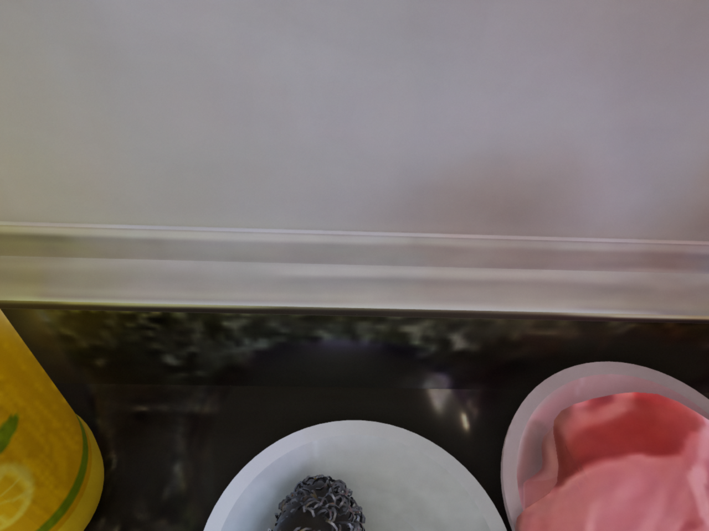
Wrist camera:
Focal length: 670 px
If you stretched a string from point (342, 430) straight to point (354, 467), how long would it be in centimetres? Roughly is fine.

2

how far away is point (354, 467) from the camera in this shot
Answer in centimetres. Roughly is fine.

23

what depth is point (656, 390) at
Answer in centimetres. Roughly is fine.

24

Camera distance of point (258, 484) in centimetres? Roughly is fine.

22

